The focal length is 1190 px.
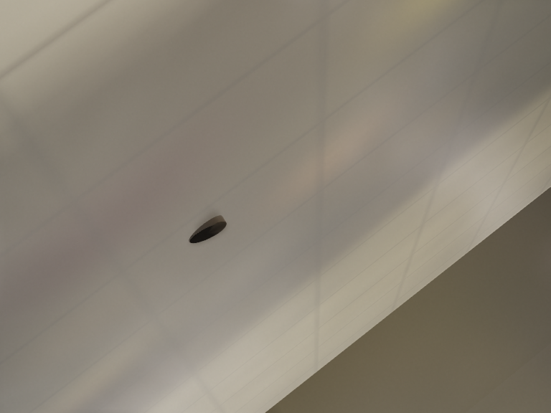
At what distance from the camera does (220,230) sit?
77.9 centimetres

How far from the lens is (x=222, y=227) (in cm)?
77.5

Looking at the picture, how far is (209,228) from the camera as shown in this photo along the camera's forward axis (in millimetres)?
761

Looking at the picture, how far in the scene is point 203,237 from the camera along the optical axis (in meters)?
0.775

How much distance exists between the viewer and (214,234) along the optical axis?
0.781 m

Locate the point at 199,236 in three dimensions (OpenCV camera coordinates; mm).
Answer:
(-49, 20, 769)

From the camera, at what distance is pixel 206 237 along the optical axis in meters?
0.779

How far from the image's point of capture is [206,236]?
0.777 meters

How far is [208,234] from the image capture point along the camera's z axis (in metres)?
0.773

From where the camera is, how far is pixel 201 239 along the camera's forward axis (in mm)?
778
